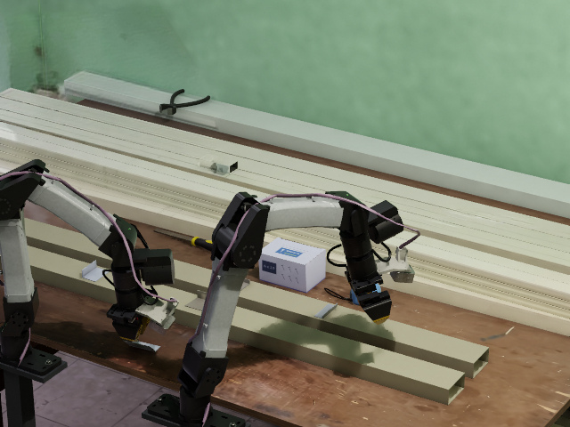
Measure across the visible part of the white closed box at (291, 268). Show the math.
Physical size ≈ 11.1 cm
Opposite edges: (286, 288), (298, 242)
Size in pixels = √((298 − 286)² + (288 − 242)²) = 48 px
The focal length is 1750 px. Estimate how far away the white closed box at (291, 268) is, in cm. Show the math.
Depth = focal length × physical size ÷ size in pixels = 1750 × 11.1 ÷ 48 = 404.7 cm
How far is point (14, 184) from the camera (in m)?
3.50
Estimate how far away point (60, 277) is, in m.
3.99
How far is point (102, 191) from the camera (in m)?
4.38
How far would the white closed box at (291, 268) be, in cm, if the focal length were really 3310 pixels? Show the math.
Depth = focal length × physical size ÷ size in pixels = 3310 × 11.1 ÷ 48 = 765.4 cm
